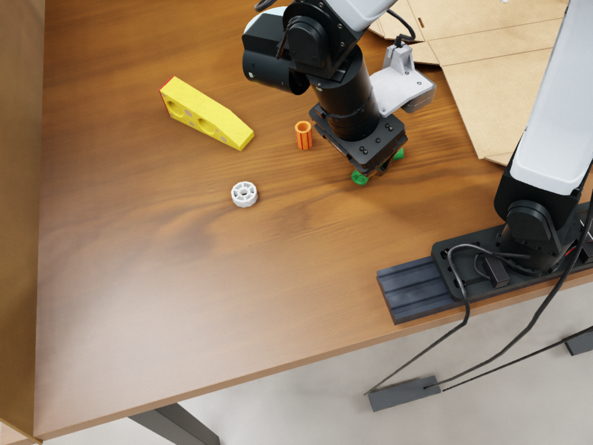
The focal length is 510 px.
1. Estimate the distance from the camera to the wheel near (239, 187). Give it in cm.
66.6 centimetres
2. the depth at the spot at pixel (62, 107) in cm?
78.2 centimetres
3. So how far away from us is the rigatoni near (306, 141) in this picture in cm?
68.5 centimetres
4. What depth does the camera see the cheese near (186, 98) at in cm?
70.6 centimetres
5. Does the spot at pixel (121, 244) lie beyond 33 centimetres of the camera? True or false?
true
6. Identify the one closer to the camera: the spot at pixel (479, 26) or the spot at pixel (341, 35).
the spot at pixel (341, 35)
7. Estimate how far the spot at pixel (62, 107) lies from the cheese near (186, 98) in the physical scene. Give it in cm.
21.8 centimetres
